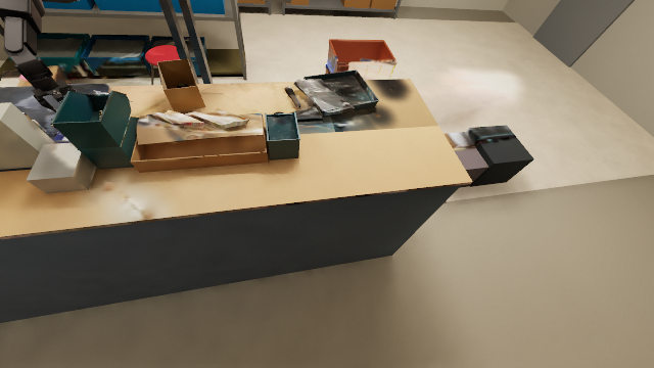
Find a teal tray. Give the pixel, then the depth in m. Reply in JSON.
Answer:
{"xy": [358, 87], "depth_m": 1.391}

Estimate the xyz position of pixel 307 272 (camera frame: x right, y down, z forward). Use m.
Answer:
(-0.141, 0.626, 1.832)

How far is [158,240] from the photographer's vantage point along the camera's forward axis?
103.1cm

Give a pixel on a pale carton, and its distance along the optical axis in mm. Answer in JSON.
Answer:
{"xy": [68, 176], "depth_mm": 838}

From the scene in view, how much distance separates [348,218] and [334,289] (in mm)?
804

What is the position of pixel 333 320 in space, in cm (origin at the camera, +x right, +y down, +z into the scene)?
(4.3, 88.7, 168.2)

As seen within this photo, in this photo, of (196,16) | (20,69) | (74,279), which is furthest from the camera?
(196,16)

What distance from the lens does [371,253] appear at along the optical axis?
1794 mm

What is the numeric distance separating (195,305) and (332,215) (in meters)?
1.164

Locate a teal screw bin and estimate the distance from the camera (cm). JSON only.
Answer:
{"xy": [125, 152], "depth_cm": 91.7}

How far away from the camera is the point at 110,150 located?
89.6 centimetres

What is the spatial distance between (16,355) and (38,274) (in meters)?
0.820

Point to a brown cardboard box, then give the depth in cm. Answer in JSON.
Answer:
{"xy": [174, 78], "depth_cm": 121.3}

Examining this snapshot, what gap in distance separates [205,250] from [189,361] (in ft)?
2.571

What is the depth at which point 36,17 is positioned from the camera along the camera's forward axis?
966 mm

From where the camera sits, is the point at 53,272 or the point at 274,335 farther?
the point at 274,335

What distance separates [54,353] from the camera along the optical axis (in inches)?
56.21

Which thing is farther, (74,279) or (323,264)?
(323,264)

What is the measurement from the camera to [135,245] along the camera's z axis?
1.027 m

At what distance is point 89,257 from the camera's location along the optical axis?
1.028 meters

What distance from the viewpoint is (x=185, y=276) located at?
1.436 m
